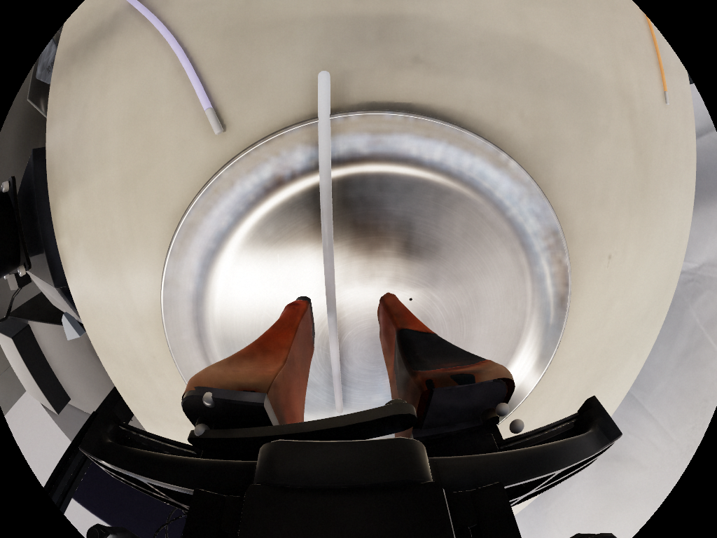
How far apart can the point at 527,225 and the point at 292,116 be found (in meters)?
0.136

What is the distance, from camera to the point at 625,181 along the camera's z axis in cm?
12.3

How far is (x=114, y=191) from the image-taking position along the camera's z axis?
11.3 cm

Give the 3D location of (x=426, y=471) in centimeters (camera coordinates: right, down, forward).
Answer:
(0.8, 2.3, 2.4)

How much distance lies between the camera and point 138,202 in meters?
0.118

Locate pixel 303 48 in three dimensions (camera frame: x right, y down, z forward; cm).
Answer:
(-2.7, -10.9, 9.7)

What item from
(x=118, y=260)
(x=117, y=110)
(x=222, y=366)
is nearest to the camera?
(x=222, y=366)

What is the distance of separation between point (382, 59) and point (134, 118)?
0.481 feet

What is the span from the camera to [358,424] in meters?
0.038

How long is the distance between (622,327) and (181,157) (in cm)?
40.1

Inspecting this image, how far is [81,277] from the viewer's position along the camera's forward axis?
0.431 ft

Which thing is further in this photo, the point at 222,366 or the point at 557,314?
the point at 557,314

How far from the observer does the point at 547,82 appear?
102mm

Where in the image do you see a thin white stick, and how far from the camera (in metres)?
[327, 183], 0.103 metres

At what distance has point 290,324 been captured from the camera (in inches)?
3.54

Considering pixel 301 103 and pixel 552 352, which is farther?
pixel 552 352

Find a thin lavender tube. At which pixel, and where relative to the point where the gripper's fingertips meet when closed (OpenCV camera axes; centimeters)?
[191, 76], offset (-8.1, -12.0, -2.9)

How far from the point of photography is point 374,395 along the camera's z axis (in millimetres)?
172

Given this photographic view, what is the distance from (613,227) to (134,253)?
1.134 ft
